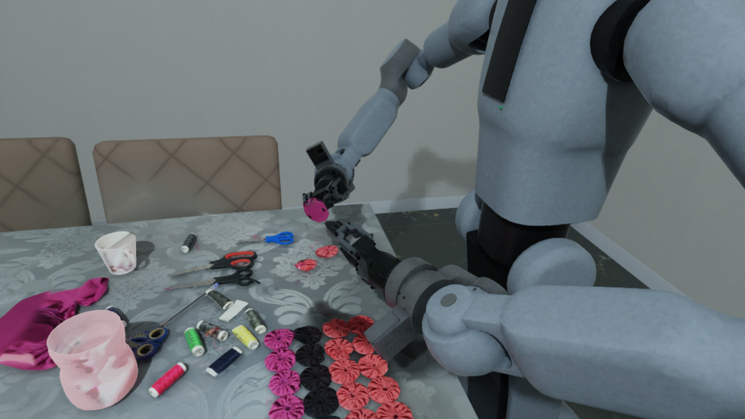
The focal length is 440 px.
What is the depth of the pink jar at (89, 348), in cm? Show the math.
True span ~ 13.8 cm
Edge pixels: (76, 315), (112, 405)
Span in pixels = sqrt((112 - 76)**2 + (405 - 315)**2) = 97 px
Depth = focal length * true span / span in pixels = 440 * 13.8 / 97 = 62.6 cm
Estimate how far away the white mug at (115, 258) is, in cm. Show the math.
True span ~ 9.0 cm
Edge pixels: (115, 232), (115, 274)
Span in pixels = 274 - 232 = 42 px
Depth = focal length * true span / span in pixels = 440 * 9.0 / 42 = 94.3 cm
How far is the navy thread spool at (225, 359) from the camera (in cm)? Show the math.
True span ~ 5.8 cm
Edge pixels: (209, 373), (239, 349)
Span in pixels = sqrt((239 - 209)**2 + (373 - 349)**2) = 38 px
Depth = focal length * true span / span in pixels = 440 * 5.8 / 38 = 67.2 cm
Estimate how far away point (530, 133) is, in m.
0.605
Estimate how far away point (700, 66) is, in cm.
37.8
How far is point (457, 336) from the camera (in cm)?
44.9
